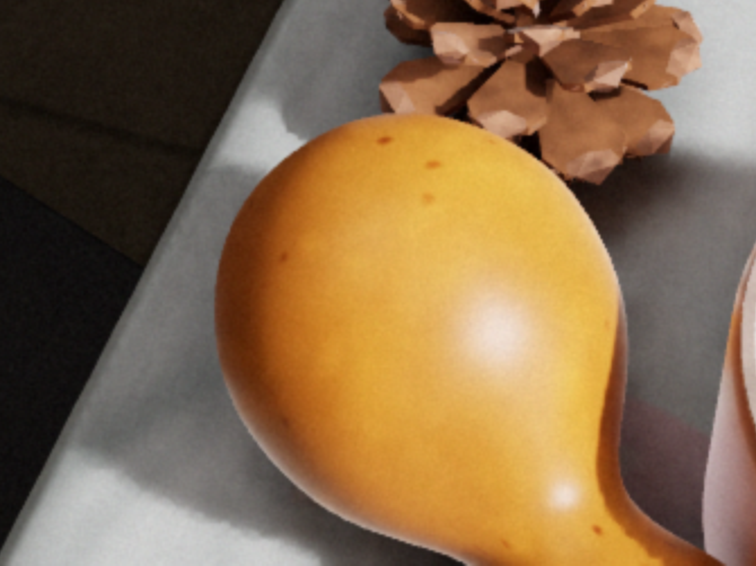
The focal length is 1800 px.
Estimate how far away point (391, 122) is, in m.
0.231
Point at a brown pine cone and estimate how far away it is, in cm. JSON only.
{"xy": [495, 21], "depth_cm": 26.9}
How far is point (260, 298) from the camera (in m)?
0.221
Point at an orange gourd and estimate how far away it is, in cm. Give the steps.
Position in the image: (445, 346)
Edge pixels: (262, 447), (624, 310)
Span in the image = √((624 - 262)² + (447 - 310)²) = 387 px
Physical span ≈ 4.9 cm
Depth = focal length × physical span / span in the image = 1800 × 4.9 / 387 = 22.8 cm
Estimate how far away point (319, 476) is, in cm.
22.2
